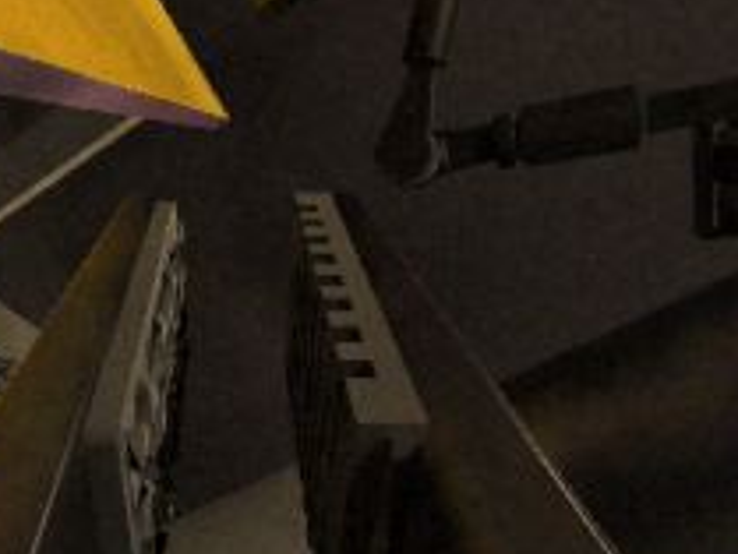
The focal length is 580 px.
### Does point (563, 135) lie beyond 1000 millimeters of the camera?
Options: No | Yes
No

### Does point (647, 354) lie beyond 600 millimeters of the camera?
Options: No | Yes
No

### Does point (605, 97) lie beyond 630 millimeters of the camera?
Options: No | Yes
Yes

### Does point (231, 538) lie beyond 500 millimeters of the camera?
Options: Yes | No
No

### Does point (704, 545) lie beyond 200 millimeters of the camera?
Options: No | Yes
Yes

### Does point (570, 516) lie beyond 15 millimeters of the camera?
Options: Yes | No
Yes

